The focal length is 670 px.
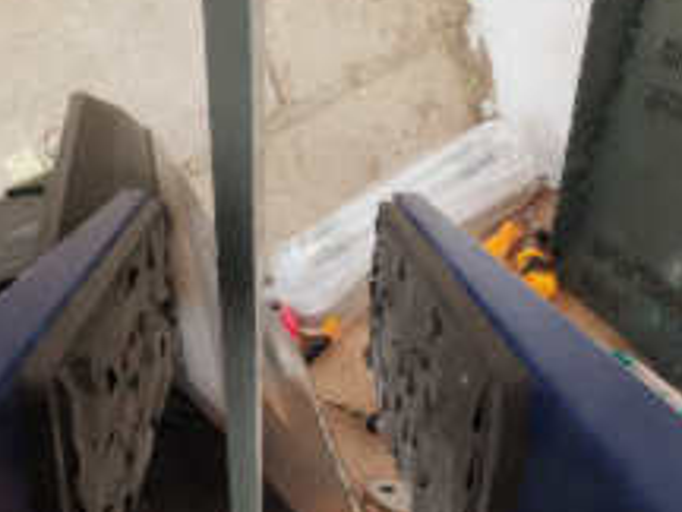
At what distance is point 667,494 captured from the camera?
3.1cm

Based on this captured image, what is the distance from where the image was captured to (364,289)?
63.5 centimetres

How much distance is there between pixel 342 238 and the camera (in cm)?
61.6

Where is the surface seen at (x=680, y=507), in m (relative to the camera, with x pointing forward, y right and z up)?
(0.030, 0.015, -0.011)

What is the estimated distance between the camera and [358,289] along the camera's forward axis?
630mm

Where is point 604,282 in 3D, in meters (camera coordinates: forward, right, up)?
(0.553, 0.207, -0.024)

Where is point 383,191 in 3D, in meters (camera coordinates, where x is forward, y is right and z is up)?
(0.654, 0.036, 0.059)

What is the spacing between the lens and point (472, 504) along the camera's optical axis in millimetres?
47

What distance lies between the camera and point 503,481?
44 millimetres

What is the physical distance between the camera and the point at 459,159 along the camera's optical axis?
67.1cm

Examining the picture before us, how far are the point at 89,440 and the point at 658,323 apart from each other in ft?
1.709

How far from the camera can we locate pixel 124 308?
6.0 cm

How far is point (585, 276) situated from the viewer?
1.879 feet
